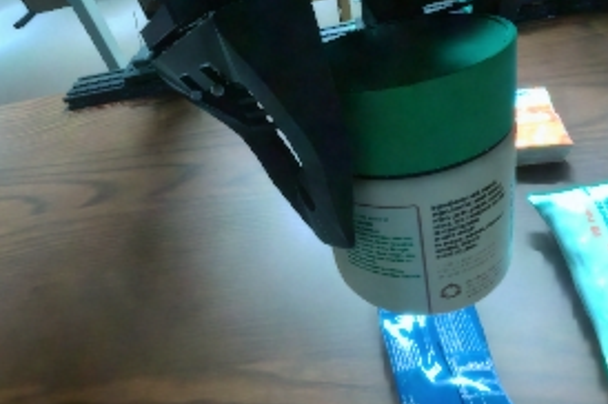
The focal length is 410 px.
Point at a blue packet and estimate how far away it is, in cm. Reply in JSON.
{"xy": [429, 380], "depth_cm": 22.1}
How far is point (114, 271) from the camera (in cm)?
35.8
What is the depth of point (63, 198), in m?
0.448
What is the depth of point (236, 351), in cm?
28.4
